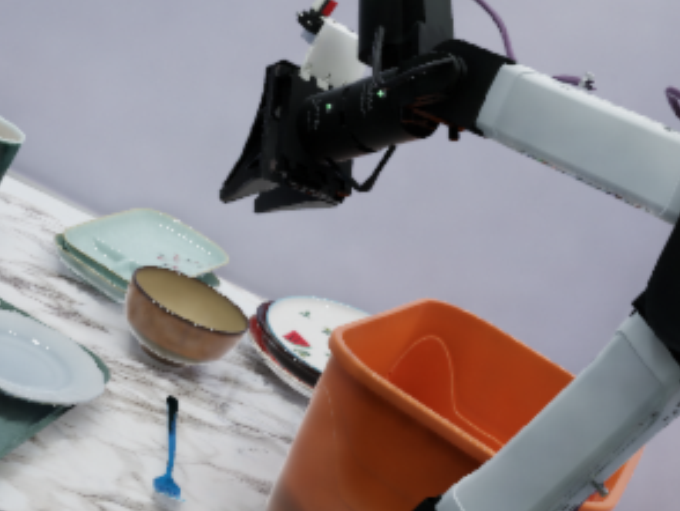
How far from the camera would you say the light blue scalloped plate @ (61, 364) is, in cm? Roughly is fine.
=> That's 105 cm.
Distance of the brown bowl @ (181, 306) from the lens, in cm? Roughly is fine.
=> About 128 cm from the camera.
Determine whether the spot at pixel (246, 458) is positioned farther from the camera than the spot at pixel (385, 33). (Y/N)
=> Y.
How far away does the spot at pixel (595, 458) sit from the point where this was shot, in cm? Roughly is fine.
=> Approximately 71 cm.
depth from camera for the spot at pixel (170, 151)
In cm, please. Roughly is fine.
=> Somewhere near 152 cm.
